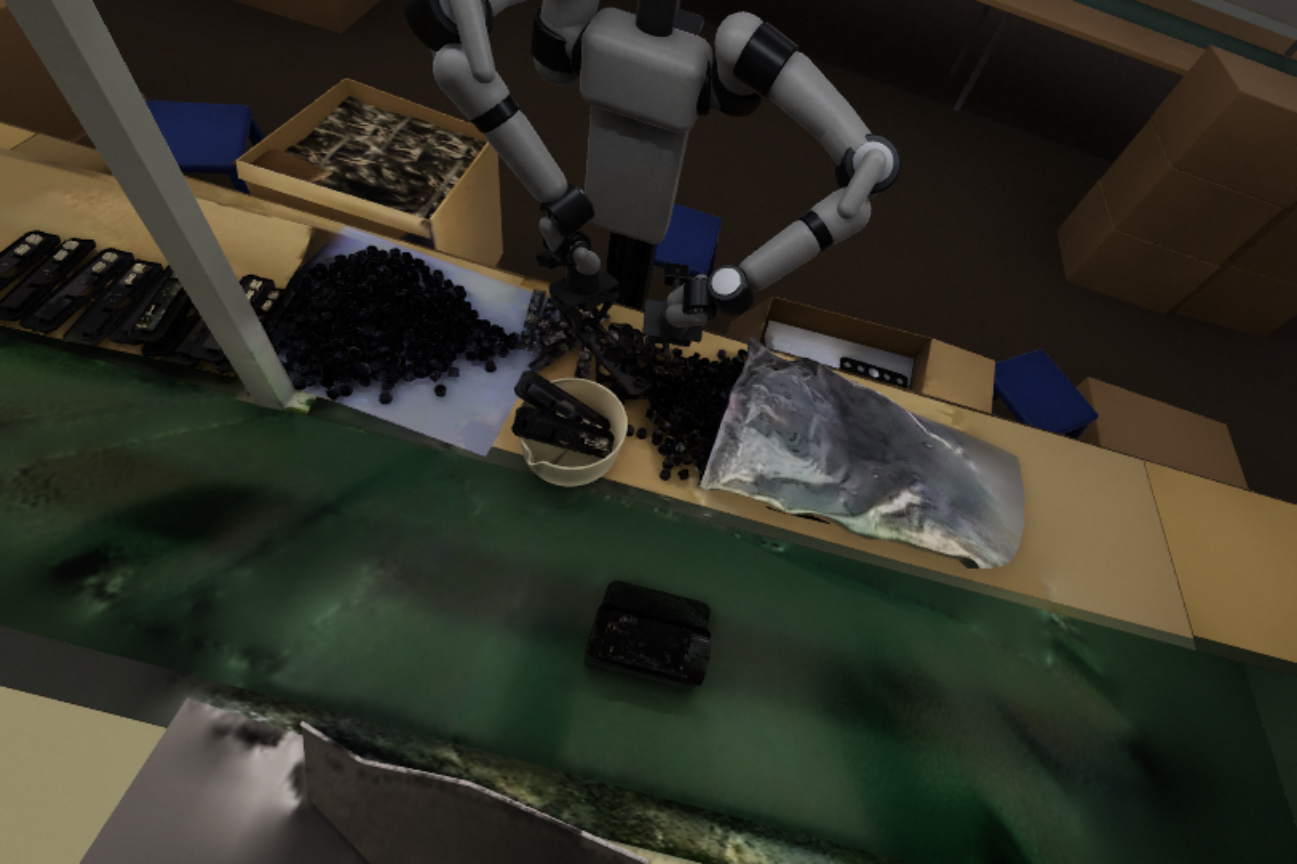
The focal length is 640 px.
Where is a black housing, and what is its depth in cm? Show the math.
Pixel: (679, 653)
Edge pixels: (594, 621), (710, 650)
Span in pixels = sqrt((710 - 594)^2 + (650 - 621)^2) = 120 px
Real span ≈ 17.5 cm
Depth = focal length * real span / span in pixels = 640 * 17.5 / 120 = 93.3 cm
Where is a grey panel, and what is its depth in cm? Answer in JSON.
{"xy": [494, 863], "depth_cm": 77.3}
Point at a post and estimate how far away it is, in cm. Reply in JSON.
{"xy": [48, 5], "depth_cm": 54.5}
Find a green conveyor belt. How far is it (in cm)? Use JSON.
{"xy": [1182, 757], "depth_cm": 107.9}
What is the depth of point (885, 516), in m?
1.114
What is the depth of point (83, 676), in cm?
78.6
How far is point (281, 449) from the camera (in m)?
1.008
